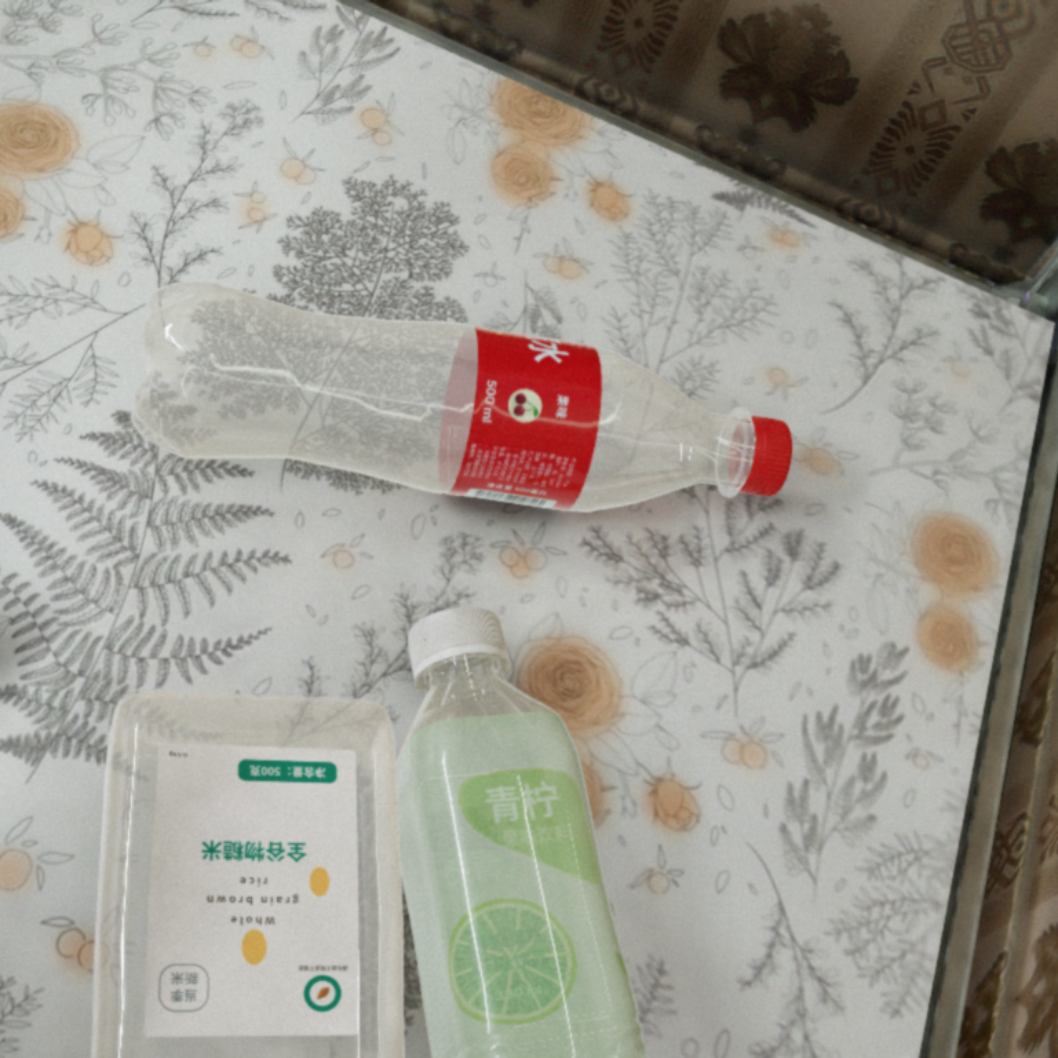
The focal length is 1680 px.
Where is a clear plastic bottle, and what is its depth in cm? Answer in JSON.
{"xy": [210, 383], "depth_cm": 56.0}
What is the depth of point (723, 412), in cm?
68.6
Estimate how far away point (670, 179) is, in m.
0.744
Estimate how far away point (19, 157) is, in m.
0.654
